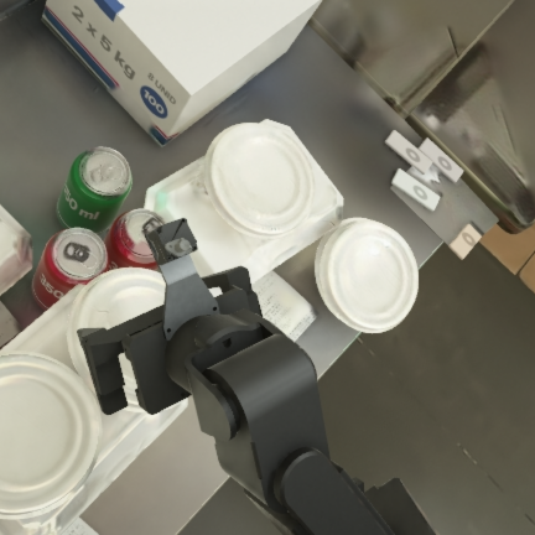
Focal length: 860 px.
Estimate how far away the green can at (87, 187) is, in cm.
91.5
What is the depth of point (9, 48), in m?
1.035
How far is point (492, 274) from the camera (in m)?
2.231
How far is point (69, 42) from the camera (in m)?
1.050
